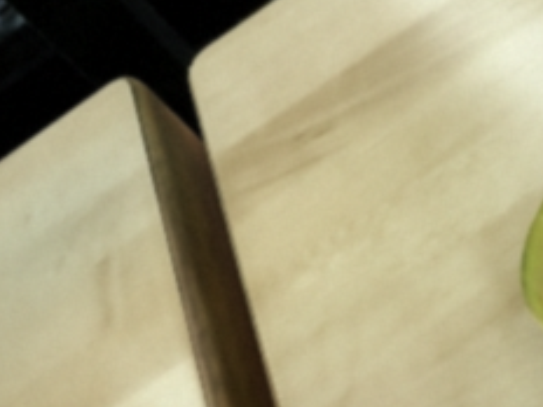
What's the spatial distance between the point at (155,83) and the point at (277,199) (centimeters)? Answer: about 64.5 cm
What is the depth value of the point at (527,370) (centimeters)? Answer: about 25.5 cm
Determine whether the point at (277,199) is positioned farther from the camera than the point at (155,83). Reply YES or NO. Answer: NO
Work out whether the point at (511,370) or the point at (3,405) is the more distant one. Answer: the point at (3,405)
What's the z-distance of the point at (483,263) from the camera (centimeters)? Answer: about 27.8 cm
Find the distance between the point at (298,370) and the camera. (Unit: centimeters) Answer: about 29.3 cm
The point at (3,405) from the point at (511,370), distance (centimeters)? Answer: about 15.2 cm
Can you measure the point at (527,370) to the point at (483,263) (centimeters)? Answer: about 3.2 cm
